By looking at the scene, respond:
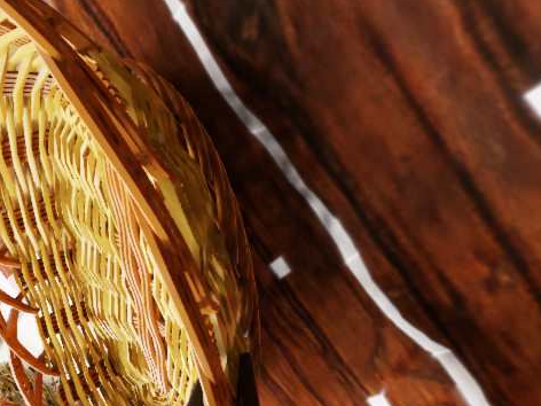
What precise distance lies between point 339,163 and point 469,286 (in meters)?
0.047

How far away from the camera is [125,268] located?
15.9cm

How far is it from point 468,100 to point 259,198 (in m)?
0.070

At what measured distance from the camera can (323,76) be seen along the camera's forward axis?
111 millimetres

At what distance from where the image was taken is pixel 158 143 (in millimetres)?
94

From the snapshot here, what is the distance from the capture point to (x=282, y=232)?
141mm

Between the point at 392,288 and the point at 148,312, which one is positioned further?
the point at 148,312

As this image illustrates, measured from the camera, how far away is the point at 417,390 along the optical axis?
0.135 metres

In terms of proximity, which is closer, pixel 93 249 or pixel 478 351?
pixel 478 351

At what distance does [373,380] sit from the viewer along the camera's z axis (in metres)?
0.144

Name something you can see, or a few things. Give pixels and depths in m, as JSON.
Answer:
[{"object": "yellow wicker basket", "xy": [128, 140], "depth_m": 0.080}]

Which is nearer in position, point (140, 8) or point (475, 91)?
point (475, 91)

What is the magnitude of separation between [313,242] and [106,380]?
0.137 m

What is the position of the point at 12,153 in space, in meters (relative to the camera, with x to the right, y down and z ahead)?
(-0.095, -0.018, 0.156)

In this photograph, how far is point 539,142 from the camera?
8.9 centimetres

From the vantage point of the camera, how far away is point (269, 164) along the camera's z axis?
132 mm

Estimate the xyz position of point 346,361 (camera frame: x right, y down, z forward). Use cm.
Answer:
(2.6, 5.5, 14.8)

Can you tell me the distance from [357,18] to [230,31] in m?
0.038
